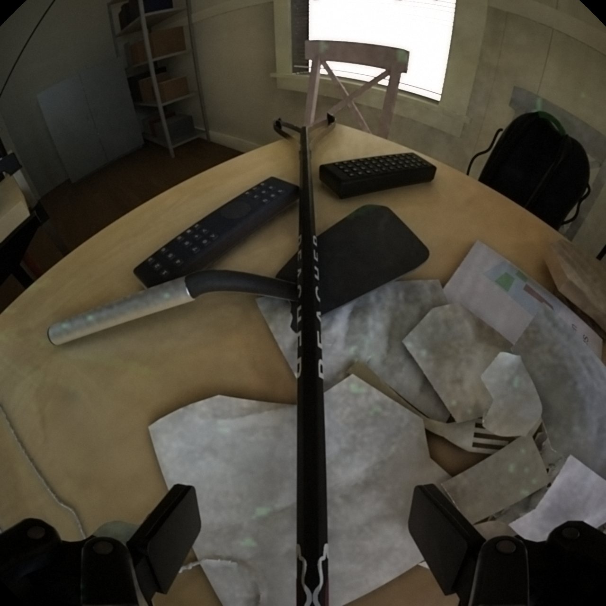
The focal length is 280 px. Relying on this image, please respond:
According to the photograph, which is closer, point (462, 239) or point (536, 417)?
point (536, 417)

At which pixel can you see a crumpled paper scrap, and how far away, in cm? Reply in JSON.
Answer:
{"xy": [485, 361], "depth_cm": 15.8}

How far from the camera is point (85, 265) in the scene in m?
0.263

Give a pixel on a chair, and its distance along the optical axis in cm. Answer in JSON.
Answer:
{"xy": [316, 53], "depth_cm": 79.1}

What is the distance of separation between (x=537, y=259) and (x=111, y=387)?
1.539 feet

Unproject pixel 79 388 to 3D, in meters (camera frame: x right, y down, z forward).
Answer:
(-0.188, 0.072, 0.177)

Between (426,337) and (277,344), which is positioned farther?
(277,344)

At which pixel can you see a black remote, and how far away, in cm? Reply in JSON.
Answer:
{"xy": [188, 252], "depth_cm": 23.4}

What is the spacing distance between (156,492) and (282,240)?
0.242 metres

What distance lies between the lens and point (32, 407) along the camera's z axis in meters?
0.161

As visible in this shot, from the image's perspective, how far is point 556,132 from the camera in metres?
0.446

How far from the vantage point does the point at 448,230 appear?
0.948 feet

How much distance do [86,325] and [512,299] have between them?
38.4 centimetres

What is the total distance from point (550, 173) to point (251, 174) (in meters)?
0.736

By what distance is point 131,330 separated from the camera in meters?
0.213

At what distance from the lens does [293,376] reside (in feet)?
0.628

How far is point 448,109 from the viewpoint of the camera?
870mm

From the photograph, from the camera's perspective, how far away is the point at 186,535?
0.063 meters

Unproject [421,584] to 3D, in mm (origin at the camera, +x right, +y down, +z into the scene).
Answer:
(73, 173, 101)

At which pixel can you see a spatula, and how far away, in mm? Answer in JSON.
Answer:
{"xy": [353, 251], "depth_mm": 229}
